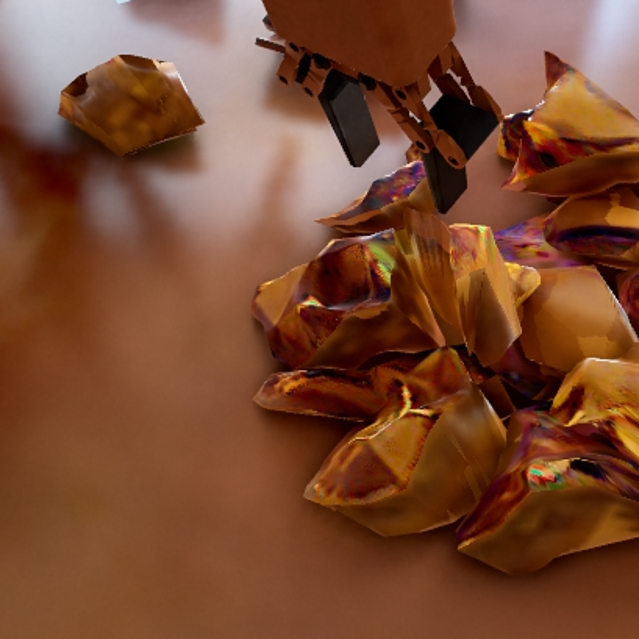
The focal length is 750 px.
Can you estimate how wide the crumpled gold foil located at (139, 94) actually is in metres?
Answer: 0.079
